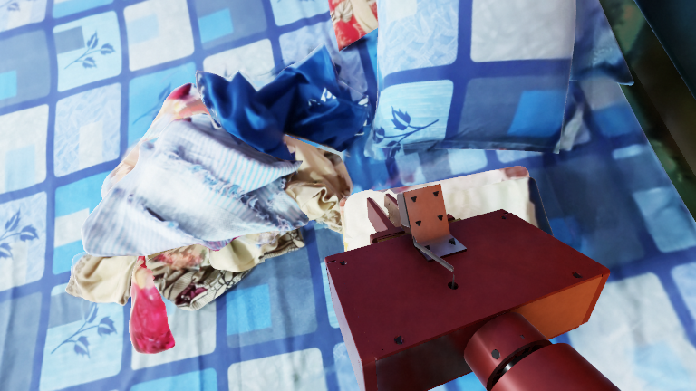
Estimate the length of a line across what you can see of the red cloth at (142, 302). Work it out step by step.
Real size ≈ 16.3 cm
Edges: (133, 269), (156, 353)
Size in pixels = sqrt((156 - 133)^2 + (353 - 269)^2) = 87 px
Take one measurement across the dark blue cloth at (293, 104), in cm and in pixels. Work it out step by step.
Real size ≈ 29.4 cm
Edges: (218, 121), (357, 91)
Size in pixels = sqrt((357 - 218)^2 + (121 - 91)^2) = 142 px
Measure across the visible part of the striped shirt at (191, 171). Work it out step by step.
Real size ≈ 23.4 cm
Edges: (188, 116), (196, 244)
Size in pixels = sqrt((196 - 188)^2 + (244 - 116)^2) = 128 px
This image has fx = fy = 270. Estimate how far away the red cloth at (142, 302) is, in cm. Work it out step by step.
Distance from the camera = focal length * real size / size in pixels = 270 * 16.3 / 87 = 50.6 cm
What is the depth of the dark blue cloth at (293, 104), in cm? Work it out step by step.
Distance from the camera = focal length * real size / size in pixels = 270 * 29.4 / 142 = 55.9 cm
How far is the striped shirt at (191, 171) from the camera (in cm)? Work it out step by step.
Distance from the camera = focal length * real size / size in pixels = 270 * 23.4 / 128 = 49.4 cm
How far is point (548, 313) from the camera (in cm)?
14.4
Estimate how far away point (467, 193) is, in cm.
48.2
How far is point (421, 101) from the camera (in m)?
0.53
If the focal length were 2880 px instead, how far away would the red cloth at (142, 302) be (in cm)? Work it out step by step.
Distance from the camera = focal length * real size / size in pixels = 2880 * 16.3 / 87 = 539.6 cm
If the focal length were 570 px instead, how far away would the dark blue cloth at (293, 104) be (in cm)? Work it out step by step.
Distance from the camera = focal length * real size / size in pixels = 570 * 29.4 / 142 = 118.0 cm
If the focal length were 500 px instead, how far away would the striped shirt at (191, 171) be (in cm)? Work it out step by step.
Distance from the camera = focal length * real size / size in pixels = 500 * 23.4 / 128 = 91.4 cm
